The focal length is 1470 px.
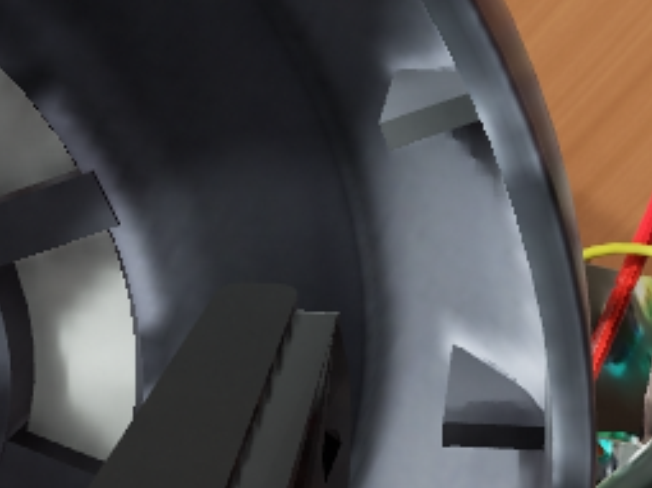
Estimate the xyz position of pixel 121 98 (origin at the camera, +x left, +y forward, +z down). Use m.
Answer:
(0.011, 0.080, -0.008)

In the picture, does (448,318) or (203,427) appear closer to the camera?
(203,427)

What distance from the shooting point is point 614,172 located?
45.8 centimetres

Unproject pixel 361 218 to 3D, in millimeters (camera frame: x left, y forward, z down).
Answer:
(-2, 85, -1)

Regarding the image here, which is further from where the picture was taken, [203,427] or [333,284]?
[333,284]

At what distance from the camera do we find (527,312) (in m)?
0.08

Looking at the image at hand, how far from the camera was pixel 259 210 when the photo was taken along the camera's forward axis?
3.25 inches

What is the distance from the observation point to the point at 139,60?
7.9 centimetres

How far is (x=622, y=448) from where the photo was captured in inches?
9.59

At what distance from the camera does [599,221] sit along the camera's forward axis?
0.46m

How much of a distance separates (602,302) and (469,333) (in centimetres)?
25.8

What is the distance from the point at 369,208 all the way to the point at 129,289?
0.048ft

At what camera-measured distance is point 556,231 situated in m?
0.07

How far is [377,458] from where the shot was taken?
0.299ft

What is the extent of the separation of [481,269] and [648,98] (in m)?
0.39

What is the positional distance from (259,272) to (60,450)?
0.02 meters

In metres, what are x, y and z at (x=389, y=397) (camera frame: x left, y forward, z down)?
(-0.004, 0.089, 0.009)

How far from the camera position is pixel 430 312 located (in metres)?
0.09
